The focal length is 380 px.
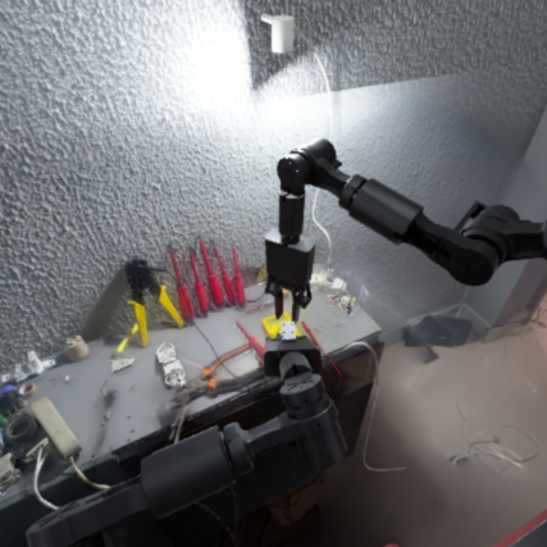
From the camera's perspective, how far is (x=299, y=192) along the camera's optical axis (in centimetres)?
65.2

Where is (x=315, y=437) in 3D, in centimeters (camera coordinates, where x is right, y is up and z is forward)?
(5.3, -20.3, 46.6)

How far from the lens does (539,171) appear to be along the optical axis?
1292 mm

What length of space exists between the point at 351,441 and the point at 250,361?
630 millimetres

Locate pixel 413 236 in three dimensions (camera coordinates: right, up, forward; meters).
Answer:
(0.225, 0.059, 0.606)

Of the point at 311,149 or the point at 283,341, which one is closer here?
the point at 311,149

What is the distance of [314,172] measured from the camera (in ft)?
2.110

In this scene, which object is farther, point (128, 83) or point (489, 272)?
point (128, 83)

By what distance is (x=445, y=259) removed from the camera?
0.570 m

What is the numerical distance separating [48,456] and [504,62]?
1.436 meters

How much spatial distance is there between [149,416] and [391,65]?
0.948 meters

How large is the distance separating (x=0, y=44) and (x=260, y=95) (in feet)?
1.429

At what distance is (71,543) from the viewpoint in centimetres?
41.6

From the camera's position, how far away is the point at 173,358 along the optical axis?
0.861 m

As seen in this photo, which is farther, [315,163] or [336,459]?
[315,163]

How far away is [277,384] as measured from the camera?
86.9 centimetres

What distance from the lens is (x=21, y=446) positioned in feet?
2.338
